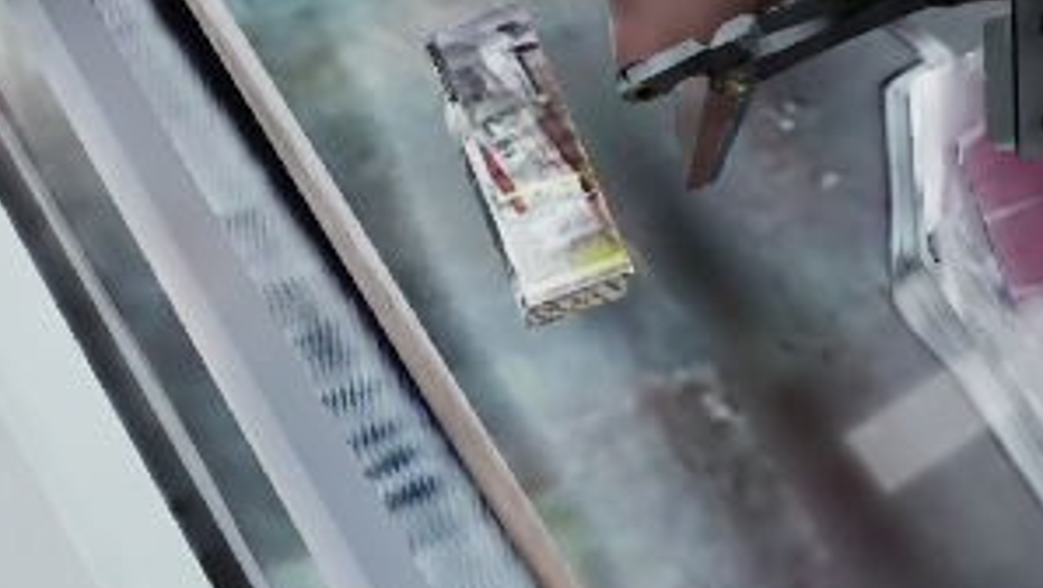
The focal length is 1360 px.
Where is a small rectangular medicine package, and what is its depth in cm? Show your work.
Pixel: (502, 103)
Edges: (472, 130), (559, 95)
Size in pixels = sqrt((559 - 472)^2 + (130 - 95)^2) = 94 px
Actual size ≈ 3.4 cm
Distance from the camera = focal length * actual size / size in pixels = 1360 * 3.4 / 94 = 49.2 cm
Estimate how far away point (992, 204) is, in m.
0.477
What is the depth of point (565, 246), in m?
0.470
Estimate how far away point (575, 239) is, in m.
0.470
